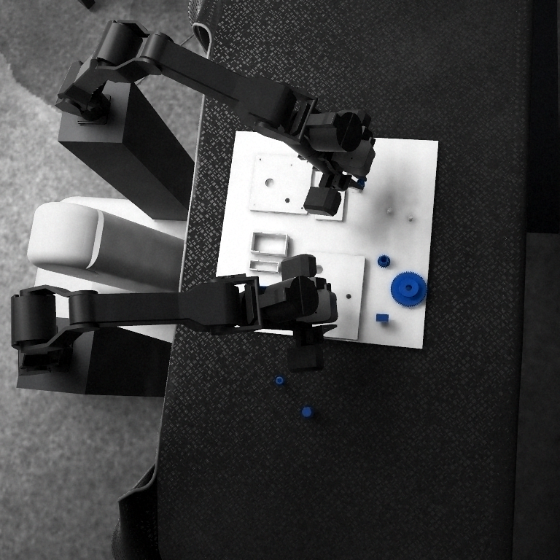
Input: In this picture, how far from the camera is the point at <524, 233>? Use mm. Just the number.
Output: 1093
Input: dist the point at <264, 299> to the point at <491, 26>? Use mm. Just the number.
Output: 728
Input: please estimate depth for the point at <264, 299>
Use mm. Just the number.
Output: 869
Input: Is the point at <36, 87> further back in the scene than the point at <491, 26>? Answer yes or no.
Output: Yes
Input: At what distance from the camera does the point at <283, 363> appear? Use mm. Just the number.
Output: 1116
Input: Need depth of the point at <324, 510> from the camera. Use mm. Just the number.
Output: 1055
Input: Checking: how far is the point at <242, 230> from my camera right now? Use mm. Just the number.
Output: 1169
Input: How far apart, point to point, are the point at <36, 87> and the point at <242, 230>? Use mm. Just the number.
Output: 1466
